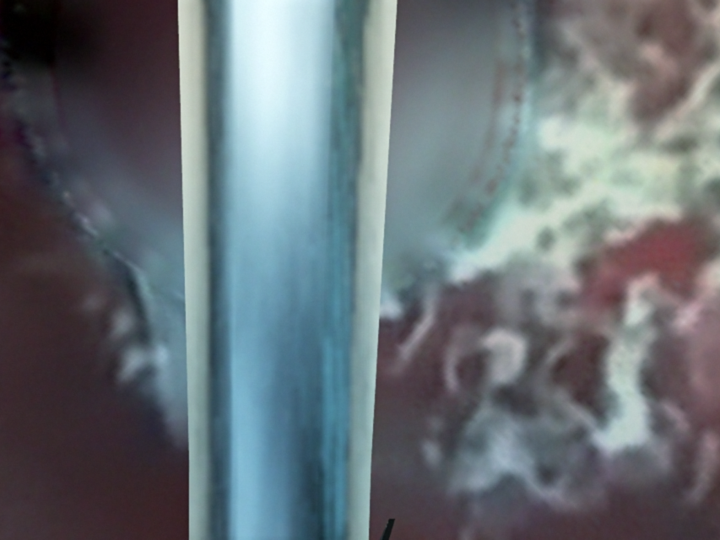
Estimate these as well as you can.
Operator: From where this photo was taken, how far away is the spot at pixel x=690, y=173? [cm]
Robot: 29.6 centimetres
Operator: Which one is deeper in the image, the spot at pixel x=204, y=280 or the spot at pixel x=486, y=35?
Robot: the spot at pixel x=486, y=35
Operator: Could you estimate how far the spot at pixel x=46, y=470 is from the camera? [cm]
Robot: 27.2 centimetres
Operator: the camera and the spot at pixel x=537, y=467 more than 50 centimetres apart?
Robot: no
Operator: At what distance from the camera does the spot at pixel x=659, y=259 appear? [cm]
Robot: 30.7 centimetres
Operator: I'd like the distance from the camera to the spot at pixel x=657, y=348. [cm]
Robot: 31.2 centimetres
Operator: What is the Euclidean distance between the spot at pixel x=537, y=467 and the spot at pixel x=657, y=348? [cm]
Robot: 6.9 centimetres
